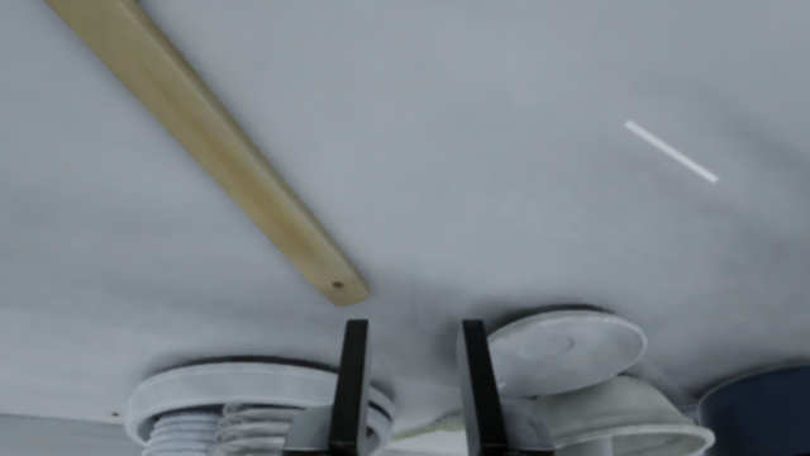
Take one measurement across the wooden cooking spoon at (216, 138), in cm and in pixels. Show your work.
Physical span ~ 2.2 cm
Endpoints: (194, 160), (235, 121)
Span in the image = sqrt((235 - 194)**2 + (160 - 121)**2) = 57 px
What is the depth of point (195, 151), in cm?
12.1
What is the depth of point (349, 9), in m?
0.099
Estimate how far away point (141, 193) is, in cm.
14.3
